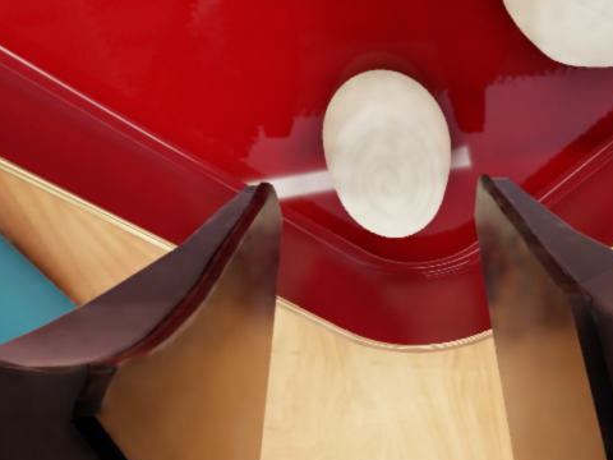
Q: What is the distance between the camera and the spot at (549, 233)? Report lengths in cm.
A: 11.0 centimetres
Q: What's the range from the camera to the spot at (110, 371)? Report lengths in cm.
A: 6.5 centimetres
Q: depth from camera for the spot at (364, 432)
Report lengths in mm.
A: 251 millimetres
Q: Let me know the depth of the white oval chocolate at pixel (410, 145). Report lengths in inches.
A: 5.8 inches
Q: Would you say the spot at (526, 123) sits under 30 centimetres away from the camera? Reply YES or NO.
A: YES
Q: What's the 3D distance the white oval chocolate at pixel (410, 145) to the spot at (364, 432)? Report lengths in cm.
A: 13.1 centimetres
